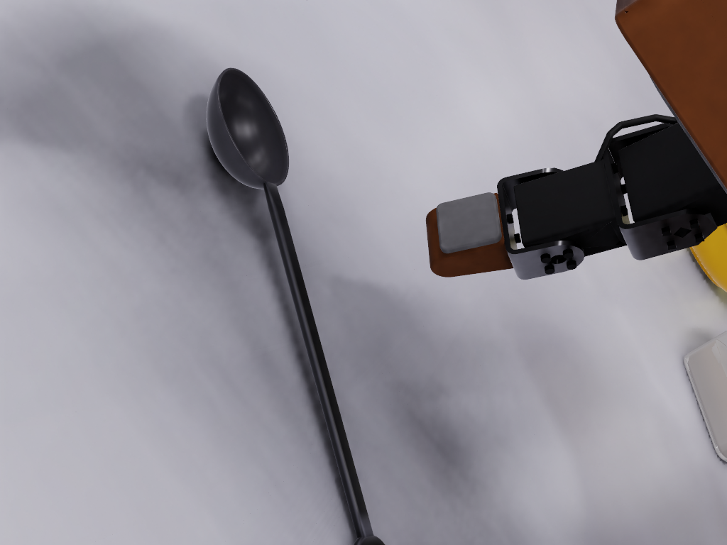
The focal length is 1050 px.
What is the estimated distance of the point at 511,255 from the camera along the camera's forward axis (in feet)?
1.299

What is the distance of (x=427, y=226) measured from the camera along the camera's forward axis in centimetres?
41.9

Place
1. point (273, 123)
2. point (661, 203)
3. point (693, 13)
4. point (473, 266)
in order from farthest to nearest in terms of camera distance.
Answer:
1. point (273, 123)
2. point (473, 266)
3. point (661, 203)
4. point (693, 13)

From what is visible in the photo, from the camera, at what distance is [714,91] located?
236mm

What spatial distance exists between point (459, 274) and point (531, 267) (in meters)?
0.029

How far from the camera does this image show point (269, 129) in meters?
0.438

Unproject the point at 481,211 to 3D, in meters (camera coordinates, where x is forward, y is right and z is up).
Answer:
(0.406, 0.046, 0.024)

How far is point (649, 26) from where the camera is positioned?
0.766ft

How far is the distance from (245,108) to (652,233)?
172mm

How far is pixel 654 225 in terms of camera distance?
0.377 metres

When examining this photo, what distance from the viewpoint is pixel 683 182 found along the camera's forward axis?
0.375m

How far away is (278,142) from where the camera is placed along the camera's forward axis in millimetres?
436

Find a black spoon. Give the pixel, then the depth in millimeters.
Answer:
(240, 142), 435 millimeters

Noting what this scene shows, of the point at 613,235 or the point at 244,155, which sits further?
the point at 244,155

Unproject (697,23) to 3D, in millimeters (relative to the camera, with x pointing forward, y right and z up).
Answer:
(231, 73, 55)

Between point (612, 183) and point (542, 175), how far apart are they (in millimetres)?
31

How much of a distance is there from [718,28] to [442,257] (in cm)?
18.8

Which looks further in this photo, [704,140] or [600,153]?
[600,153]
